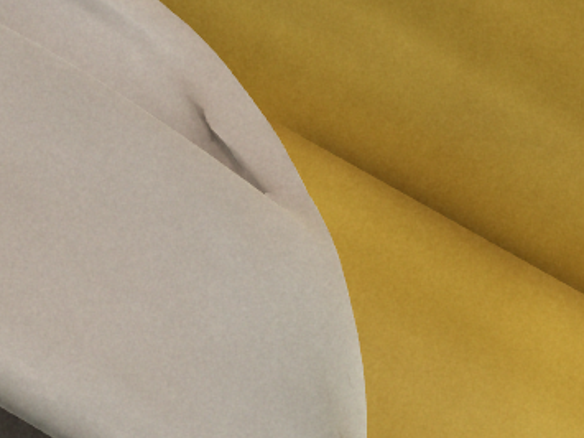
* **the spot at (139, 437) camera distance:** 7.0 cm
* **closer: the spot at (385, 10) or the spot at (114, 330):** The spot at (114, 330)
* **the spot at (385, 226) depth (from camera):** 24.1 cm
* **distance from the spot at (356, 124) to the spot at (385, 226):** 2.4 cm
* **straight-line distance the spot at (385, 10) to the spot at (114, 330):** 15.7 cm
